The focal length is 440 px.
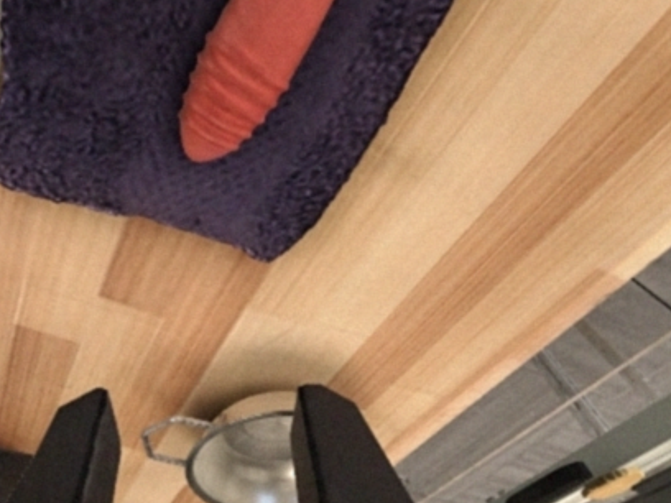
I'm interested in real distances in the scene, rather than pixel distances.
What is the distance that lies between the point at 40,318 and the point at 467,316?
19.1 centimetres

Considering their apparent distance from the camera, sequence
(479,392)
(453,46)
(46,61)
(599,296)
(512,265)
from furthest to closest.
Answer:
1. (479,392)
2. (599,296)
3. (512,265)
4. (453,46)
5. (46,61)

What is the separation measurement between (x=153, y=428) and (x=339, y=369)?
9.4 centimetres

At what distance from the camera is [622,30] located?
160 mm

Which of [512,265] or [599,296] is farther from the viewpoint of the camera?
[599,296]

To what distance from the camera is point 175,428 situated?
0.735 ft

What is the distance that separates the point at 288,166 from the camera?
14.5 cm

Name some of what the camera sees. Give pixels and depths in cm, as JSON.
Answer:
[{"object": "silver metal container", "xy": [232, 464], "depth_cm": 23.5}, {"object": "spoon", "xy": [267, 36], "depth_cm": 11.1}]

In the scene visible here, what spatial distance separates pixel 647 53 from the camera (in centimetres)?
16.6

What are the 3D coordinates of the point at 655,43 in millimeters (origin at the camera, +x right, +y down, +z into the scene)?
(88, -60, 165)

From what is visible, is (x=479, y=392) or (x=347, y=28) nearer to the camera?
(x=347, y=28)

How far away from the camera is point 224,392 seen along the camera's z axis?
21.5 cm

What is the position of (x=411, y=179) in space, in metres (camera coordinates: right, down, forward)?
(0.023, -0.025, 0.171)

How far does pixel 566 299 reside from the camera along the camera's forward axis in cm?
22.2

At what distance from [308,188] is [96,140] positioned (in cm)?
7.0

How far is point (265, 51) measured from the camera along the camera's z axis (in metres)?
0.112

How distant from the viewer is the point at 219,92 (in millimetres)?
114
